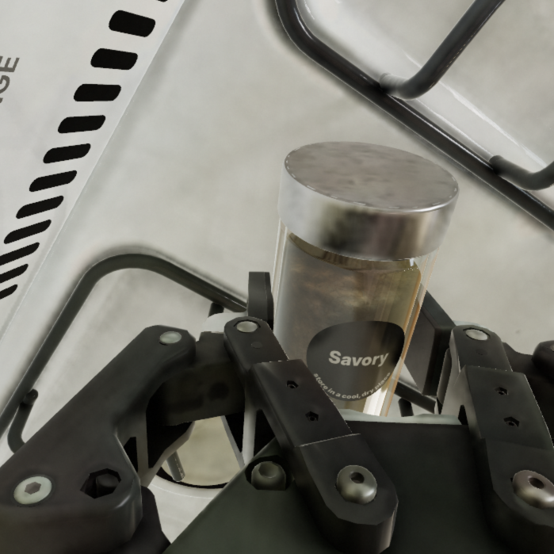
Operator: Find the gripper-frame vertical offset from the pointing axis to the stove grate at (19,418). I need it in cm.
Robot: 9.0 down
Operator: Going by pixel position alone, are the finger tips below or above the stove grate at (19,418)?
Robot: above
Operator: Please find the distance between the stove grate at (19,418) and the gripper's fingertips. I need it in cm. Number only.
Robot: 17.5
